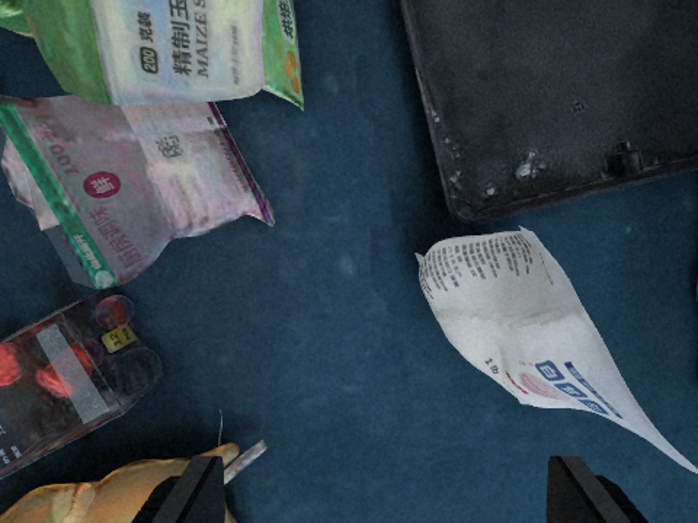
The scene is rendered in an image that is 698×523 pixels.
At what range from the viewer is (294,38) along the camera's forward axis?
0.396 meters

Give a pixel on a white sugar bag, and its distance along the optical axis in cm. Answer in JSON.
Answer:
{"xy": [528, 349], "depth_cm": 31.7}

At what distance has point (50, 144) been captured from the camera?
32.7cm

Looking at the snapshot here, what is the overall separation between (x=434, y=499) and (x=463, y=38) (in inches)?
14.28

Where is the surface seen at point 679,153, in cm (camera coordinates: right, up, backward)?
(24.5, 8.0, -42.0)

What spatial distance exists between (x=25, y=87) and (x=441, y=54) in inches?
11.96

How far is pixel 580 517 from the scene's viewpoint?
0.417 feet

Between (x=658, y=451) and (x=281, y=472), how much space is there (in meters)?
0.309

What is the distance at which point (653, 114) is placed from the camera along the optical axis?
41.7 cm

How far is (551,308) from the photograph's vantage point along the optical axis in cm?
28.9

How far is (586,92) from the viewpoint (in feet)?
1.368

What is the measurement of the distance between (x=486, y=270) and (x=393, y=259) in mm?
114

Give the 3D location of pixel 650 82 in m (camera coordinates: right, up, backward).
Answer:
(0.220, 0.131, -0.415)

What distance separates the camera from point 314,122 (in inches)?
16.93

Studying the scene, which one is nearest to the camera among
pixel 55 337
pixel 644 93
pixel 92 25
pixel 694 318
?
pixel 92 25

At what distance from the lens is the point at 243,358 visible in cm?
46.0

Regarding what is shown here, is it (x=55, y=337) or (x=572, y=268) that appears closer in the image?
(x=55, y=337)

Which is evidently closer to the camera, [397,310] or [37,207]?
[37,207]
